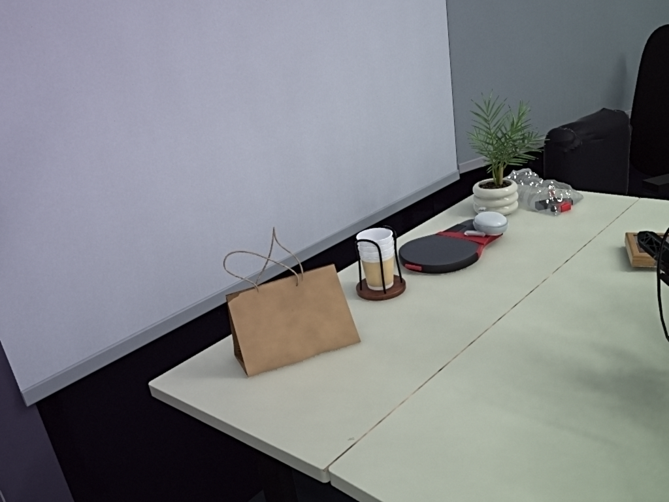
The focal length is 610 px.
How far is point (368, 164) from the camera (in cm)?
183.1
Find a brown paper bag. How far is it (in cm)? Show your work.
Pixel: (313, 317)
Edge pixels: (228, 313), (338, 277)
Size in pixels = √((338 − 228)² + (313 − 277)²) = 116 px
Actual size ≈ 20.1 cm
Depth = focal length × actual size ÷ size in pixels = 610 × 20.1 ÷ 116 = 105.7 cm
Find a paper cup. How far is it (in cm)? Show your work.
Pixel: (377, 234)
Edge pixels: (356, 236), (391, 236)
Size in pixels = 391 − 356 = 35 px
Actual size ≈ 7.4 cm
Depth = focal length × actual size ÷ size in pixels = 610 × 7.4 ÷ 35 = 129.0 cm
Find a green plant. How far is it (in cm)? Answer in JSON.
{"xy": [488, 192], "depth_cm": 155.3}
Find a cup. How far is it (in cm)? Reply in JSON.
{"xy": [375, 280], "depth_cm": 124.7}
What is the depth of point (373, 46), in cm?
176.0
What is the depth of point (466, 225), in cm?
147.3
